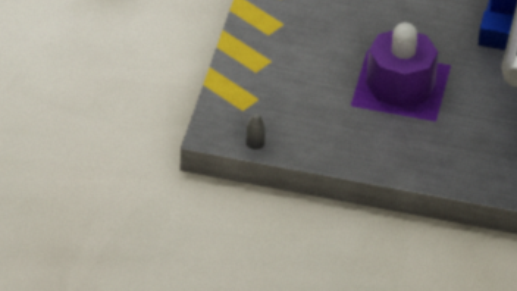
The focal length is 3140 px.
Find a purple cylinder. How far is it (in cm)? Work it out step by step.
Pixel: (398, 55)
Edge pixels: (398, 107), (406, 22)
Size in the image = √((406 - 398)² + (107 - 22)²) = 85 px
Physical size ≈ 3.3 cm
Distance from the camera = focal length · physical size / size in the image = 3140 · 3.3 / 85 = 121.9 cm
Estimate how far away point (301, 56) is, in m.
1.19
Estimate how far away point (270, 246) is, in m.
1.13
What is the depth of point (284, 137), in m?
1.16
